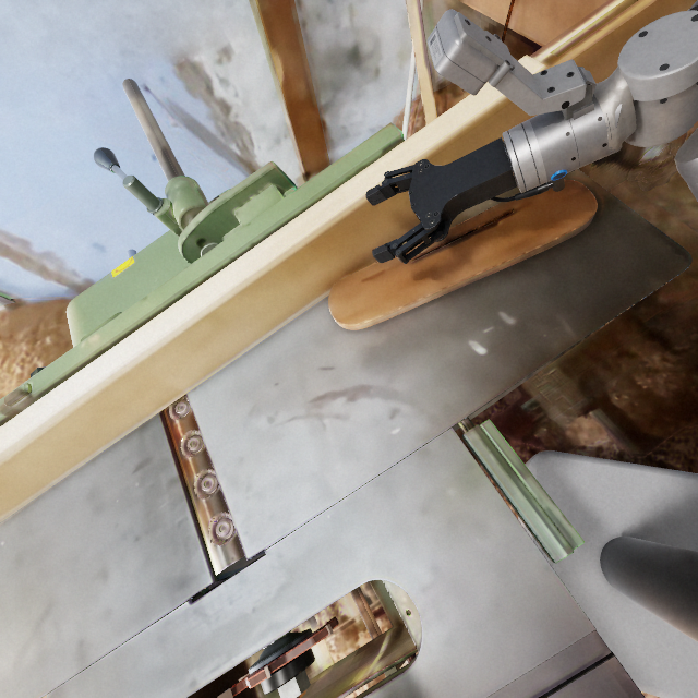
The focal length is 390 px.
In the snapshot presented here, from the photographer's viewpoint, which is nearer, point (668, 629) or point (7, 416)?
point (7, 416)

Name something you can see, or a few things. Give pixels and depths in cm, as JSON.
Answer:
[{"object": "fence lever", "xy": [141, 192], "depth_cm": 59.1}]

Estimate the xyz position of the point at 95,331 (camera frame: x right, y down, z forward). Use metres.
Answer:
(-0.350, -0.025, 0.536)

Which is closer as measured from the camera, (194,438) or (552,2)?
(194,438)

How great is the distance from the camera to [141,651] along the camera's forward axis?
0.49 meters

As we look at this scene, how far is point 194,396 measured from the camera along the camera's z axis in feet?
2.00

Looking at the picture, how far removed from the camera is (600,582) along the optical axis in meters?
0.91

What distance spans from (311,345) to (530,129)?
0.37 metres

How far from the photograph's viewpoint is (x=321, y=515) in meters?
0.49

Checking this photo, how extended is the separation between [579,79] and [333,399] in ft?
1.37

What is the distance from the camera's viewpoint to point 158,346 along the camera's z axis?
1.658 feet

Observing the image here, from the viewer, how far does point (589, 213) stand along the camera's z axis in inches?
19.90

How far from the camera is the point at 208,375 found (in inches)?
23.93

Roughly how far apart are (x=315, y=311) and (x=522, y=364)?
30.2cm

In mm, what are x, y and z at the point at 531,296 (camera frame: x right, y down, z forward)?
(239, -69, 508)

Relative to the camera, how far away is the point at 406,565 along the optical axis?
440 millimetres

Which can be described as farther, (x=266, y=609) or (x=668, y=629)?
(x=668, y=629)

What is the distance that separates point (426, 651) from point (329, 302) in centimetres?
43.5
